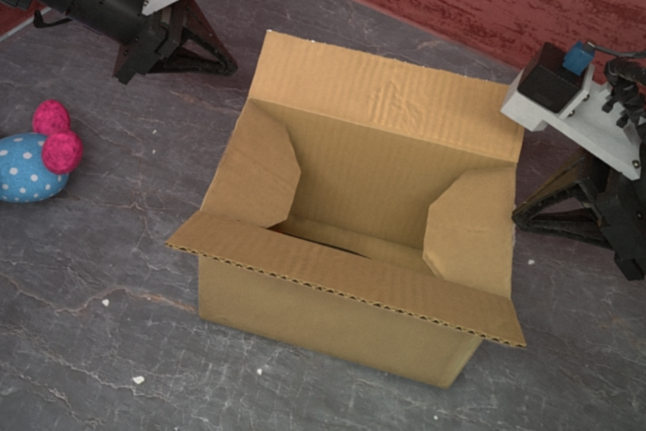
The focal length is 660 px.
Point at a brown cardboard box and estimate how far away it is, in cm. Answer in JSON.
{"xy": [389, 167], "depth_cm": 58.8}
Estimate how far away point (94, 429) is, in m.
0.53
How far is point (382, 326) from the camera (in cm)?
52.7
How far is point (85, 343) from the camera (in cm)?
57.2
